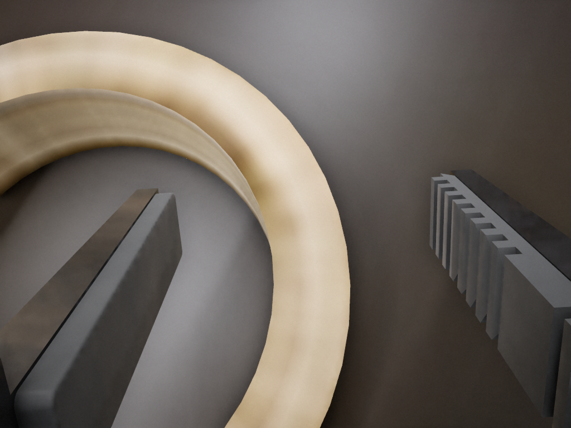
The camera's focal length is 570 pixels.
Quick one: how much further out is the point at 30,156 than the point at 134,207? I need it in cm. 4.3 cm
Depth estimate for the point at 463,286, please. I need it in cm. 7.9 cm
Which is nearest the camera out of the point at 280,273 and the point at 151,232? the point at 151,232
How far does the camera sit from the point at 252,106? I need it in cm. 10.7 cm
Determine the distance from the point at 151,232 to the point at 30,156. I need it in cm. 6.8 cm
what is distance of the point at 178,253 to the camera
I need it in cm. 9.4 cm
